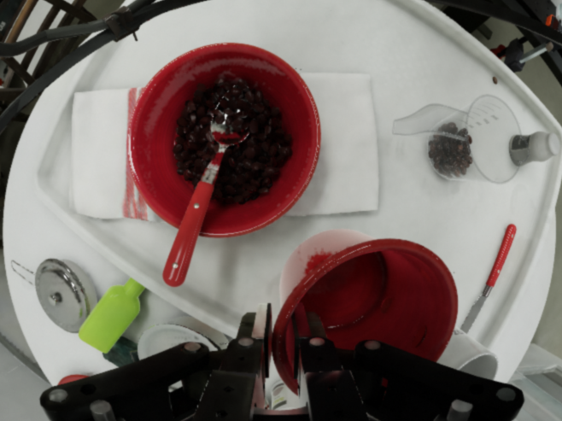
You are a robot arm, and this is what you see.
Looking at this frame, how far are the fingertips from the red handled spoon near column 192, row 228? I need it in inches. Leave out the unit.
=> 4.0
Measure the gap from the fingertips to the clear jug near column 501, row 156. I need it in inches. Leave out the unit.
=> 10.4
